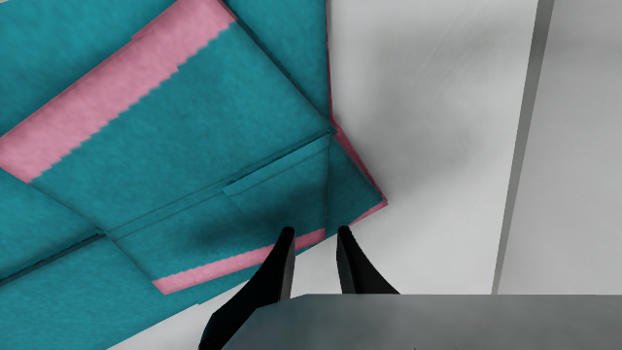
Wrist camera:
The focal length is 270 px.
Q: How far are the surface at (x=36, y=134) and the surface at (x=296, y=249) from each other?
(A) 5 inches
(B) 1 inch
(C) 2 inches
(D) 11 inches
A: A
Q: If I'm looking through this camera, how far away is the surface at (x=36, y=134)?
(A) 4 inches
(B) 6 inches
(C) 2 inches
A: A
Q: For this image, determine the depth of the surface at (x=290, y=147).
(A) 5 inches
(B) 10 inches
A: A
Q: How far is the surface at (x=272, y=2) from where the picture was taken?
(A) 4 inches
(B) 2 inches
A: A
